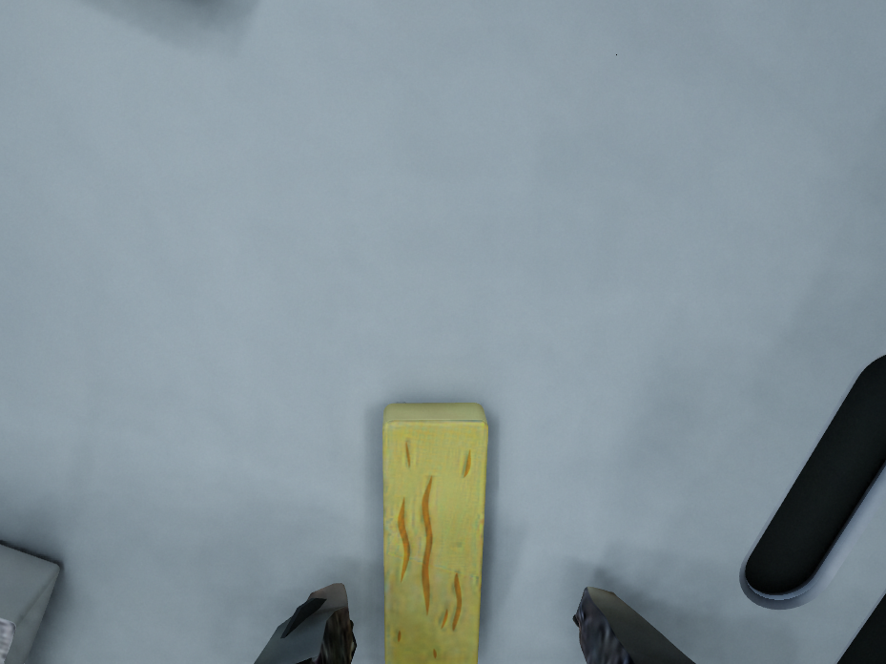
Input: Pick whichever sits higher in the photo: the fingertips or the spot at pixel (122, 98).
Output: the spot at pixel (122, 98)
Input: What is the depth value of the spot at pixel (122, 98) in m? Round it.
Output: approx. 0.15 m
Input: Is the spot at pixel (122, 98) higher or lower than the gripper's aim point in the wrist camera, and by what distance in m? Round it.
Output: 0.11 m up
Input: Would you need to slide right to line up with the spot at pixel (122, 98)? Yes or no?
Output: no
